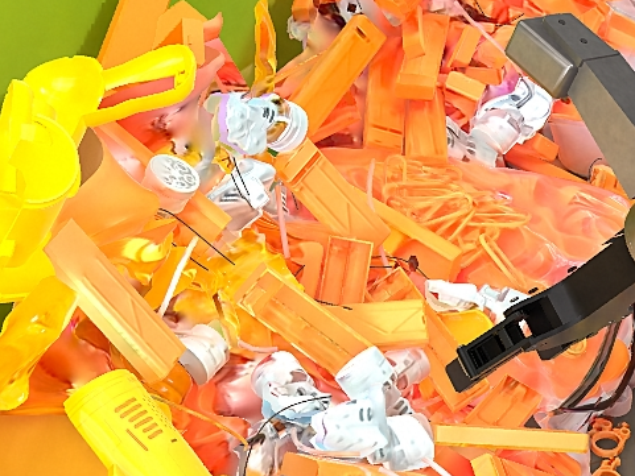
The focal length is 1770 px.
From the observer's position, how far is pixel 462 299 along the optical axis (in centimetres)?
125.7

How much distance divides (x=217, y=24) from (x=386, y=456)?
1.072ft

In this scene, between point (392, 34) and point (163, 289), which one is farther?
point (392, 34)

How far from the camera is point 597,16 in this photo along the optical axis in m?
1.490

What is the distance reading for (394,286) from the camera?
127.0 centimetres

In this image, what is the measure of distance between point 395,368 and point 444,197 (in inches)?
7.17

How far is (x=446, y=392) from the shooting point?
1.236m

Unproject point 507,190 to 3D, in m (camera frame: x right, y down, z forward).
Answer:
(0.151, -0.038, 1.402)

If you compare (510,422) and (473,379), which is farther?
(510,422)

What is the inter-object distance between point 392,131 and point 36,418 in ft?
1.580

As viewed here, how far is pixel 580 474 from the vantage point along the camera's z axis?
1.257m

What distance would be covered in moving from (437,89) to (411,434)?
42.9cm

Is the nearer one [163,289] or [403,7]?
[163,289]

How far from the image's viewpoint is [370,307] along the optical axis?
120.0cm

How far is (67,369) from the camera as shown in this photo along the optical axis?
1.090m

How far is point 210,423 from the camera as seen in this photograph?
1.130 metres

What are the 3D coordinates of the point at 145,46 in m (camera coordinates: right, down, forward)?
(-0.117, -0.131, 1.214)

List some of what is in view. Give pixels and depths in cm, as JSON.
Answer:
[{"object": "translucent orange plastic bag", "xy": [489, 205], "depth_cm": 135.6}]
